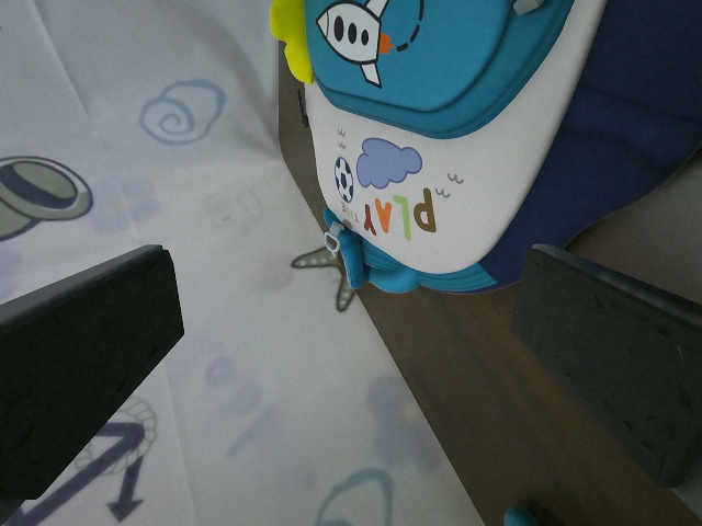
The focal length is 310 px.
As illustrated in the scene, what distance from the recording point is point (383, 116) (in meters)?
0.199

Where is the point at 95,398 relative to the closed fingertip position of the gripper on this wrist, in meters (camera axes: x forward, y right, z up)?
(-0.028, -0.043, -0.015)

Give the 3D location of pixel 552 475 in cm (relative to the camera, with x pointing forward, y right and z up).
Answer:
(23.9, 15.3, -16.1)

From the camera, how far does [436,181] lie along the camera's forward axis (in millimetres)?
193

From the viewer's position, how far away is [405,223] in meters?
0.233

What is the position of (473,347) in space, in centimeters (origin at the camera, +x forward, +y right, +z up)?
(27.8, 10.8, -7.5)

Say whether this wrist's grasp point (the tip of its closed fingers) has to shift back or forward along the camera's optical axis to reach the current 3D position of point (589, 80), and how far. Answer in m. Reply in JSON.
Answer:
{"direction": "forward", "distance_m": 0.036}

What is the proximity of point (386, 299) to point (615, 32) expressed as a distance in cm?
32.0

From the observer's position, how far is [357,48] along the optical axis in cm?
19.4

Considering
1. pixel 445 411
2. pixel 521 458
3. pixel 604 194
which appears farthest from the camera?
pixel 445 411

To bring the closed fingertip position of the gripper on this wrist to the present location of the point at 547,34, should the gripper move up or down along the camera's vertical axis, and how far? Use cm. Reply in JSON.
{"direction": "up", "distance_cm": 9.3}

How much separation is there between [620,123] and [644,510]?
22.1 centimetres

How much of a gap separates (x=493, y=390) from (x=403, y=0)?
0.926 feet

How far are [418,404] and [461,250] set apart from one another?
274mm

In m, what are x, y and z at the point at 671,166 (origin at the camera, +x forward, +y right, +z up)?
(0.112, 0.114, 0.034)

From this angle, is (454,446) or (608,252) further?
(454,446)

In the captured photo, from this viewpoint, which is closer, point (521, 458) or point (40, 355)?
point (40, 355)

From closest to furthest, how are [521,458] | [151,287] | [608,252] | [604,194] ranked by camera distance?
1. [151,287]
2. [604,194]
3. [608,252]
4. [521,458]

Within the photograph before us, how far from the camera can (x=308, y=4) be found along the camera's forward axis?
0.742 ft

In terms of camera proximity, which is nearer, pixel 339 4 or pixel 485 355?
pixel 339 4

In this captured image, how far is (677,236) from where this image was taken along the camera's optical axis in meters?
0.139

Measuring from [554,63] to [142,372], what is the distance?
167 mm

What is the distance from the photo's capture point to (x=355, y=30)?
0.621 feet

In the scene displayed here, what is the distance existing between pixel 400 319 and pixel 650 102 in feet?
0.991

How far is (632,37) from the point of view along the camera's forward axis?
0.104m

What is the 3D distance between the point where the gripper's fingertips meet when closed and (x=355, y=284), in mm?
241

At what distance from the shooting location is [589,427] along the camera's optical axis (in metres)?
0.201
